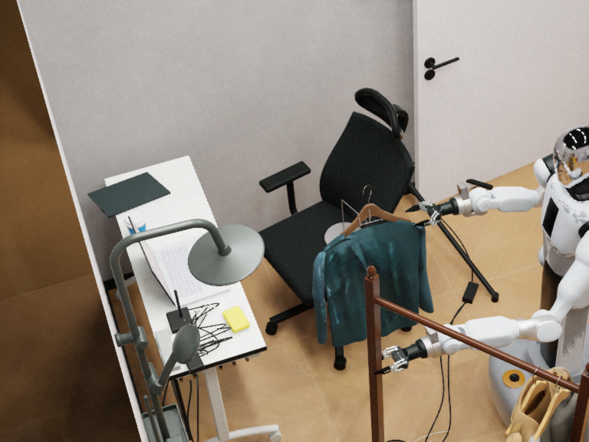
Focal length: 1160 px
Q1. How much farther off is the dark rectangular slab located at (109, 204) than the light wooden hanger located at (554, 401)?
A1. 160 cm

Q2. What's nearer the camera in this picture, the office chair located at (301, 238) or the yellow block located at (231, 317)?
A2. the yellow block

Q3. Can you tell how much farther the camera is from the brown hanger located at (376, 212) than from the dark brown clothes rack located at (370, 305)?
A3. 71 cm

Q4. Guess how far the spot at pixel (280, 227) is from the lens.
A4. 534 cm

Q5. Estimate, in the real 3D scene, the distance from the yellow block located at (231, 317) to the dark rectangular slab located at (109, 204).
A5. 90 cm

